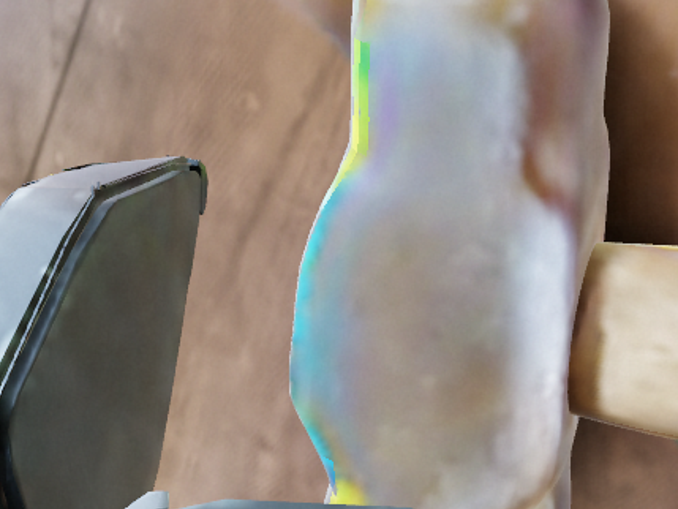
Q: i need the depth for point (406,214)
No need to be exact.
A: The depth is 14 cm.
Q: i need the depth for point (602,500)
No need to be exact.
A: The depth is 19 cm.
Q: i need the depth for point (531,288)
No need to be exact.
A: The depth is 14 cm.
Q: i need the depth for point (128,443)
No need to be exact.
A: The depth is 8 cm.
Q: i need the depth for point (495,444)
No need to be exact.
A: The depth is 15 cm.
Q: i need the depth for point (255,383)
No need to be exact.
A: The depth is 21 cm.
